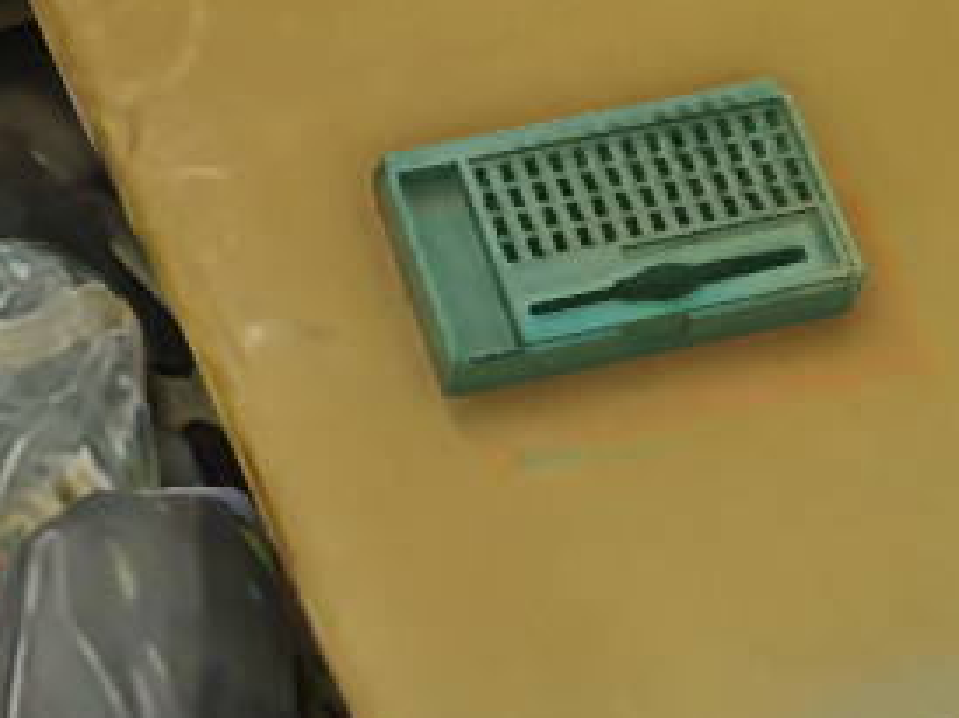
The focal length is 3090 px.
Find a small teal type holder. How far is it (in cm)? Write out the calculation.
Pixel: (666, 187)
Endpoints: (402, 279), (832, 187)
Span in the image = √((832 − 402)² + (279 − 187)²) = 440 px
True span ≈ 12.2 cm
Distance from the camera = focal length × true span ÷ span in the image = 3090 × 12.2 ÷ 440 = 85.7 cm
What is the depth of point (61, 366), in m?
0.939
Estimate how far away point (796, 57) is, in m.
0.891
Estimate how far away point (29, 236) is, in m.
0.986
